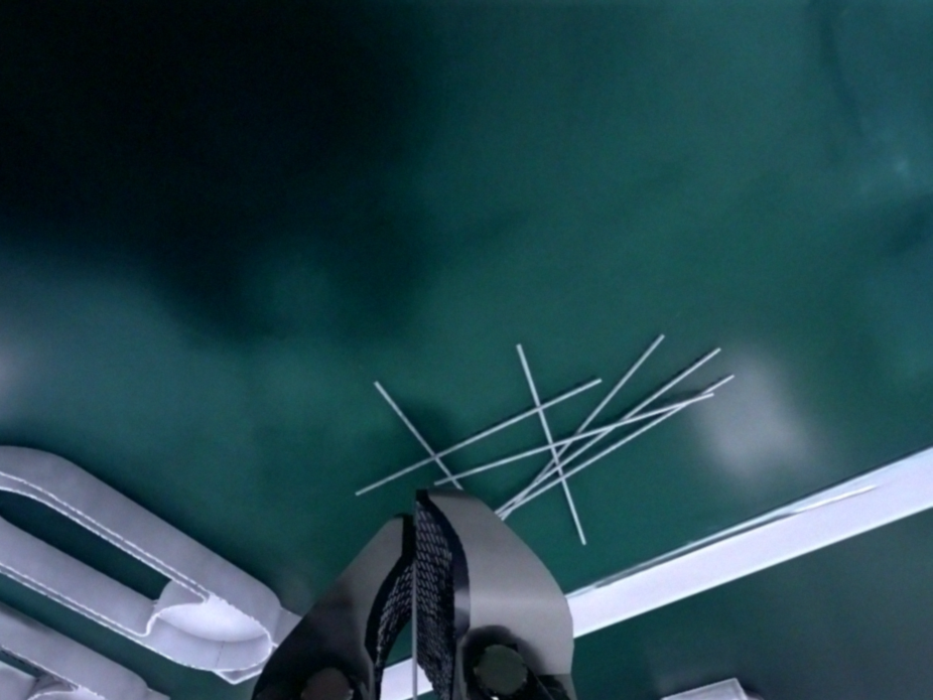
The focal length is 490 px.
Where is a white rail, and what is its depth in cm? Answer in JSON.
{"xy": [601, 600], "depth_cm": 24.6}
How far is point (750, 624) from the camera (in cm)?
27.9
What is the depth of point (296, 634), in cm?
9.2
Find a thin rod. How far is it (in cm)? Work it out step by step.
Position in the image: (425, 461)
Edges: (335, 503), (628, 366)
Apparent size = √((628 - 335)² + (503 - 366)²) = 323 px
Real size ≈ 12.5 cm
Distance = focal length · real size / apparent size = 490 · 12.5 / 323 = 19.0 cm
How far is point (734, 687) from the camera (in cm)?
30.8
